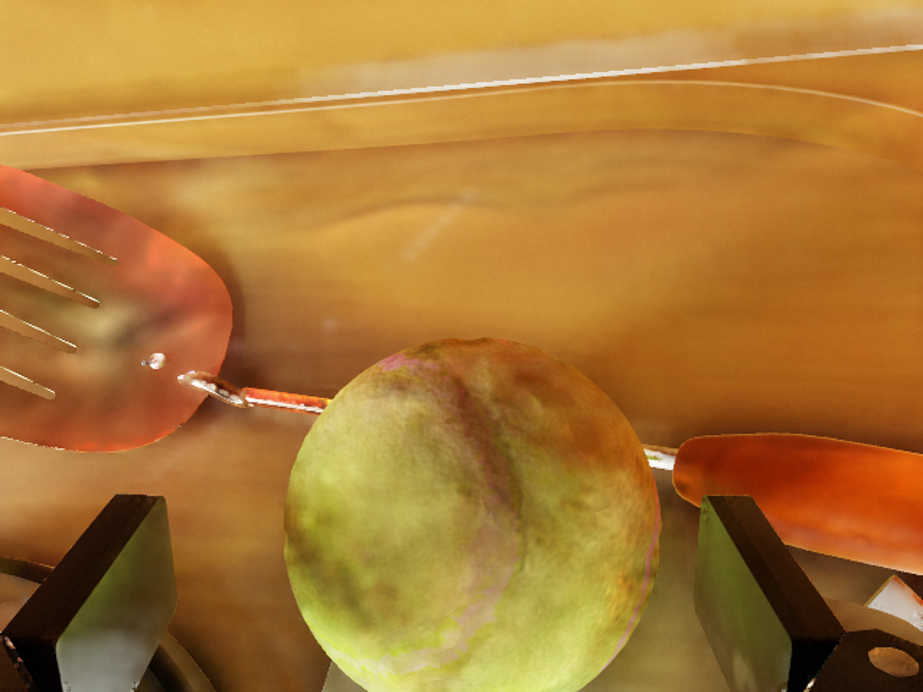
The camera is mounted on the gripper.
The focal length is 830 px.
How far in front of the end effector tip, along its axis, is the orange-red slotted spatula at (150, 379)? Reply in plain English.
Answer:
The gripper's remaining advance to be level with the orange-red slotted spatula at (150, 379) is 0.057m.
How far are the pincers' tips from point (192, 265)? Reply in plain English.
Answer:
From the fingertips, the distance to point (192, 265) comes to 0.107m.
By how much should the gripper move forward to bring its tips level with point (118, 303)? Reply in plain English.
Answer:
The axial distance from the jaws to point (118, 303) is 0.071m.
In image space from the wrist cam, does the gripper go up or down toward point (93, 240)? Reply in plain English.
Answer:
To aim directly at point (93, 240), the end effector must shift, in its own camera frame, up.
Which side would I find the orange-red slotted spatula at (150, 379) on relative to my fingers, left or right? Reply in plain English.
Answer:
To reach the orange-red slotted spatula at (150, 379), the hand has to go left.
